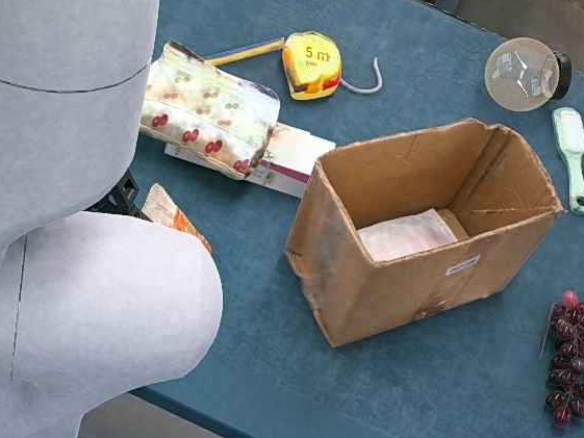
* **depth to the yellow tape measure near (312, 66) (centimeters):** 130
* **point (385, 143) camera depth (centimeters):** 112
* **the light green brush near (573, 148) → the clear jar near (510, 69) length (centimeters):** 13
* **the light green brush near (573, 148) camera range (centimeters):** 136
